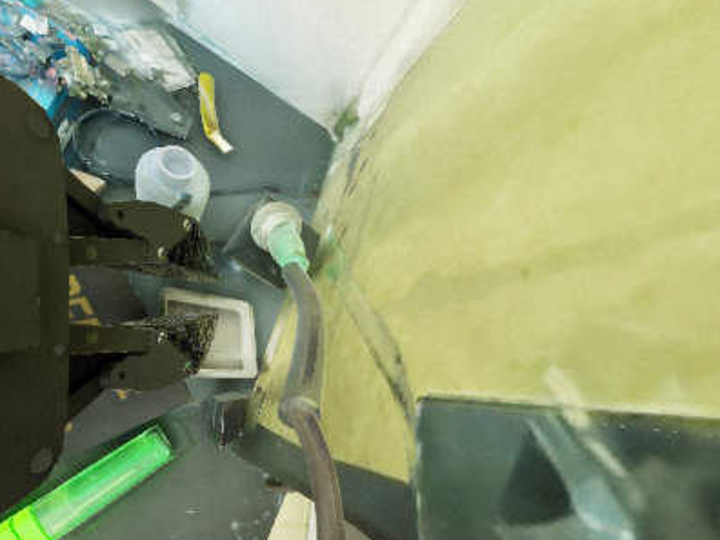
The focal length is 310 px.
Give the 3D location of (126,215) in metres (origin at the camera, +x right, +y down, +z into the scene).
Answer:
(-0.080, -0.017, 0.100)

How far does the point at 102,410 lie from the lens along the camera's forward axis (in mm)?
143

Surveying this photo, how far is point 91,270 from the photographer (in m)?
0.15

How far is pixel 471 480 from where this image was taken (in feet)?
0.21

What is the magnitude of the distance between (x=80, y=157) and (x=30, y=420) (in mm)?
208

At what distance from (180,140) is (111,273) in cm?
12.7

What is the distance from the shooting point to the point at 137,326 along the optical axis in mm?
116

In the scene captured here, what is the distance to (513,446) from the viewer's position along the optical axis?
0.205 ft

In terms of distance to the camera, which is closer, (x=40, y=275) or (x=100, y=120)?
(x=40, y=275)

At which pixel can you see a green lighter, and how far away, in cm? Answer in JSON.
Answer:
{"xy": [113, 477], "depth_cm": 15.1}

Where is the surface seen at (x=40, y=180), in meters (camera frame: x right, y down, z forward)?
(-0.065, -0.017, 0.059)

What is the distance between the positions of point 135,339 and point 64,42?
0.729ft

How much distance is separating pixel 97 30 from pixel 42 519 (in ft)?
0.99

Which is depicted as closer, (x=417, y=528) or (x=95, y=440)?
(x=417, y=528)

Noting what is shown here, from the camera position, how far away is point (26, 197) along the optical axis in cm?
5.5

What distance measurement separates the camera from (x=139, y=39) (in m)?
0.24

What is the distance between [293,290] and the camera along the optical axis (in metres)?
0.13

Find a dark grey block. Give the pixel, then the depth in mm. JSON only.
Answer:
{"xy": [230, 404], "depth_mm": 172}

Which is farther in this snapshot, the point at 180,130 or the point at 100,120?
the point at 180,130
